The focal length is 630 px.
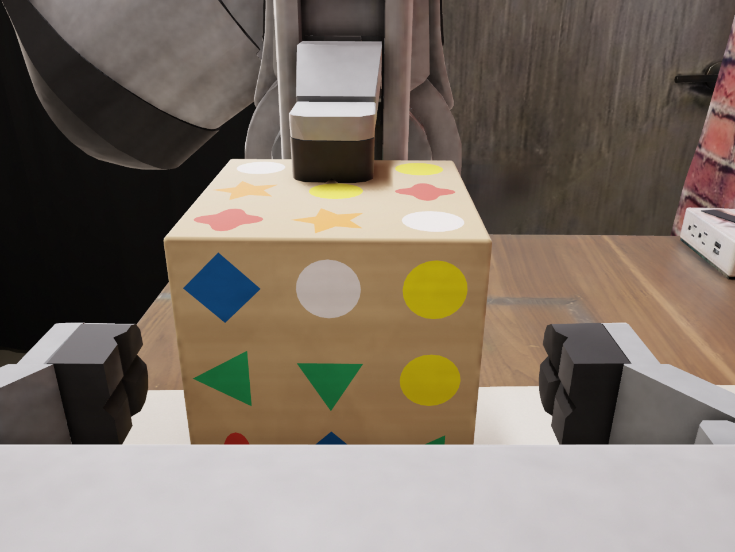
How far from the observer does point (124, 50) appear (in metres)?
0.29

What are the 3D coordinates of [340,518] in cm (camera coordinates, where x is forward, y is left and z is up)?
(6.2, 0.3, -2.4)

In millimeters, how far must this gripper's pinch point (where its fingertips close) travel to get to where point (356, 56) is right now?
73

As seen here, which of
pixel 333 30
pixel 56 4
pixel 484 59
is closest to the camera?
pixel 333 30

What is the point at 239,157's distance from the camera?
2.00m

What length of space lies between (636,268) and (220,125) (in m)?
0.61

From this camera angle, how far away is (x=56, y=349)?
4.29 inches

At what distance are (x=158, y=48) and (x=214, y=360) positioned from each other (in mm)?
219

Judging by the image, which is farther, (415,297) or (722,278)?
(722,278)

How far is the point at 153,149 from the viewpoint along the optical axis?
317 millimetres

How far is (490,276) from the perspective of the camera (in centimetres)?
76.1

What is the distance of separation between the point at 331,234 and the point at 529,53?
2.01m

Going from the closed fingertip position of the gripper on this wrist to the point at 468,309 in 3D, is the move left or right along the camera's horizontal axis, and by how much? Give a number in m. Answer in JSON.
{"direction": "right", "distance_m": 0.022}

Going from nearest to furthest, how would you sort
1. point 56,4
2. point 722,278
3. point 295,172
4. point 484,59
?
point 295,172
point 56,4
point 722,278
point 484,59

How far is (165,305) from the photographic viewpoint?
0.69 m

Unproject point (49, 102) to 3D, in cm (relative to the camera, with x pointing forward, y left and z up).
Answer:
(30.1, 15.1, 8.2)

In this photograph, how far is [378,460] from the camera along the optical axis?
7.0cm

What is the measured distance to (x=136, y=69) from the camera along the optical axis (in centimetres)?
28.9

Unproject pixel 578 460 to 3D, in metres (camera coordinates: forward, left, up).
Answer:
(0.070, -0.023, -0.020)

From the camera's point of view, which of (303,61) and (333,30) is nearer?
(303,61)

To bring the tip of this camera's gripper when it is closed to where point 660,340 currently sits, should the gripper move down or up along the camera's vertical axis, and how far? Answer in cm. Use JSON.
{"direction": "down", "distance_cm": 4.8}

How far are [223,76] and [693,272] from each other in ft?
2.20

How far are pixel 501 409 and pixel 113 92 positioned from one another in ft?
1.16

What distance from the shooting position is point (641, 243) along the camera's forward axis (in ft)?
2.83

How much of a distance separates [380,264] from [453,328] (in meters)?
0.02

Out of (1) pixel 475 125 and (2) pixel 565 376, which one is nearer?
(2) pixel 565 376

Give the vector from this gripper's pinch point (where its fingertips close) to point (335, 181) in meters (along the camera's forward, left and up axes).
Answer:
(0.008, 0.002, 0.035)
